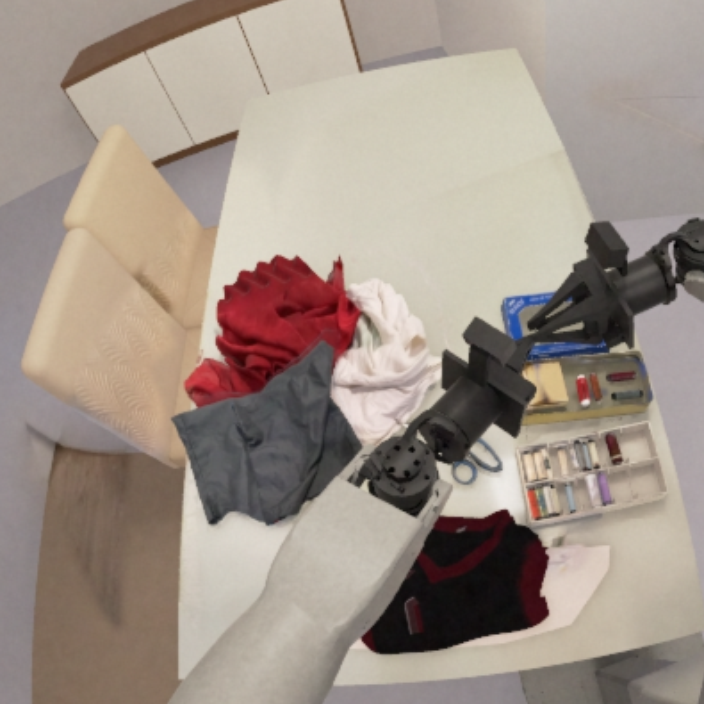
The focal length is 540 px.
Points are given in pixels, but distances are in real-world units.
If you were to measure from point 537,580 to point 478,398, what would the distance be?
462 millimetres

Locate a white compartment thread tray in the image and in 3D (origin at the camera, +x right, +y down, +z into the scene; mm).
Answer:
(637, 469), at (494, 208, 841)

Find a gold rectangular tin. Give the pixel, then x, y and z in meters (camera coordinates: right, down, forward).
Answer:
[589, 362], at (0.443, 0.021, 0.950)

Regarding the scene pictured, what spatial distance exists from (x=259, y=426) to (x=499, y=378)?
2.042ft

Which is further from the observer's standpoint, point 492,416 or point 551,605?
point 551,605

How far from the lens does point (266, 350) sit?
1.088 m

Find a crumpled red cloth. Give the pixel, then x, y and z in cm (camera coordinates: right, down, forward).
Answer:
(262, 327), at (-18.1, -5.0, 109.5)

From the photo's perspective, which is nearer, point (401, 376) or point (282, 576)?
point (282, 576)

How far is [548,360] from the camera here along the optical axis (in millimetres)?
950

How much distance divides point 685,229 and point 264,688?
1.968 feet

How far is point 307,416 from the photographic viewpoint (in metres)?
1.010

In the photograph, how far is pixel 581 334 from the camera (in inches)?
21.96

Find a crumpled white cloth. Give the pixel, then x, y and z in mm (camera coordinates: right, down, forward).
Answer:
(369, 380), at (33, 53, 1000)

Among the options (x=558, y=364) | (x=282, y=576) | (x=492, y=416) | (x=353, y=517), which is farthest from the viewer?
(x=558, y=364)

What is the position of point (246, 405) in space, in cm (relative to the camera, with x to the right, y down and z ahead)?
(-20.7, 10.5, 105.2)

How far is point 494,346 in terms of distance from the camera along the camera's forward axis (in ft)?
1.514

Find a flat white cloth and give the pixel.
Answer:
(574, 567)

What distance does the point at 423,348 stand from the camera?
101.4cm

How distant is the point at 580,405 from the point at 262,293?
0.683 meters

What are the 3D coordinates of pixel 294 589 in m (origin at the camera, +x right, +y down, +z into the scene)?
(-0.047, 0.186, 0.399)

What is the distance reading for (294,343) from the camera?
3.554ft

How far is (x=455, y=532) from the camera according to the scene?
86.8 cm
